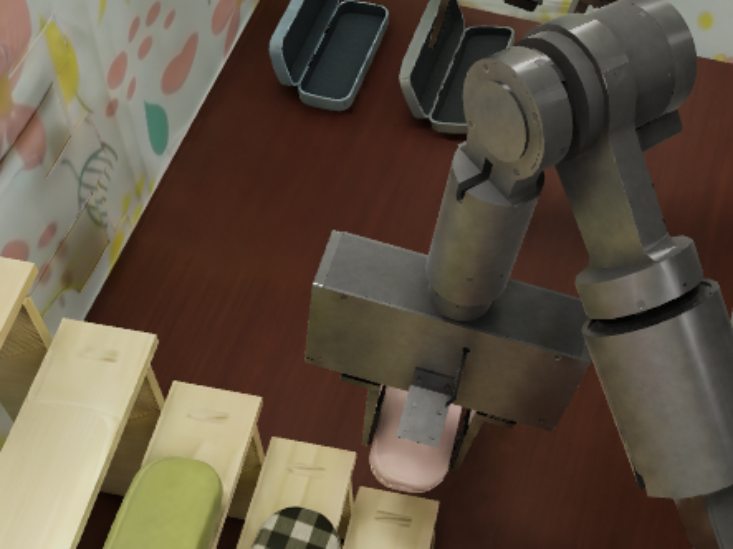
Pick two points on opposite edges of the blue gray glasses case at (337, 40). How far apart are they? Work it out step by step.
Physical size ≈ 11.0 cm
Edges: (284, 14), (372, 58)
Size in pixels = √((372 - 284)² + (58 - 14)²) = 98 px
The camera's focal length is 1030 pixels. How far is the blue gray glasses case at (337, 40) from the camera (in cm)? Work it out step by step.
Depth = focal length · physical size / size in pixels = 1030 · 11.0 / 98 = 115.6 cm
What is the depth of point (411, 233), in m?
1.05
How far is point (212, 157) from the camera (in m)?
1.10
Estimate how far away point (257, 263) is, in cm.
103.3
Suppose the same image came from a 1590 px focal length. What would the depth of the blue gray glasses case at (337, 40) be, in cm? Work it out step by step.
Depth = focal length · physical size / size in pixels = 1590 · 11.0 / 98 = 178.5 cm
